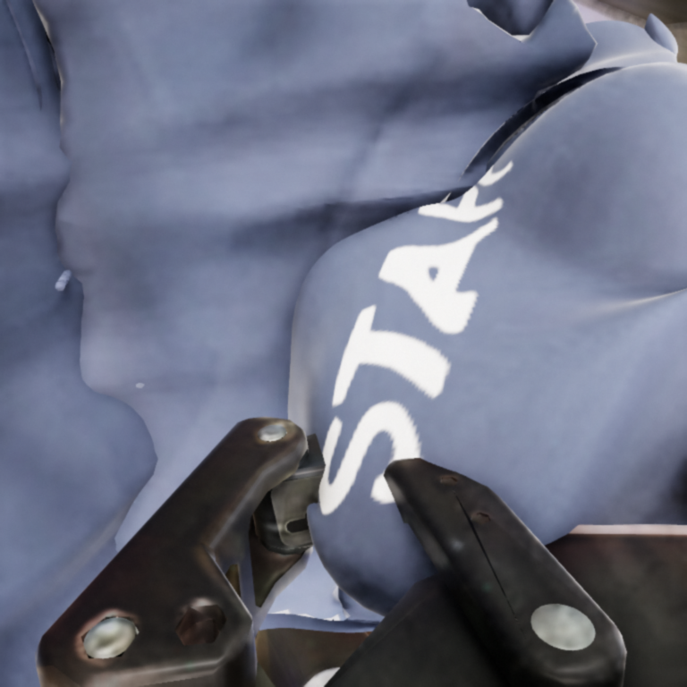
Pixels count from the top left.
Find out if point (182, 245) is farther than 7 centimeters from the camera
Yes.
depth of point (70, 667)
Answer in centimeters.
~7.1 centimeters.
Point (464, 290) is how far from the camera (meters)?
~0.130 meters.
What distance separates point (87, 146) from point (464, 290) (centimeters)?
~8.7 centimeters.
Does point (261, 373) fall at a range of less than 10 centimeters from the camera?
No.
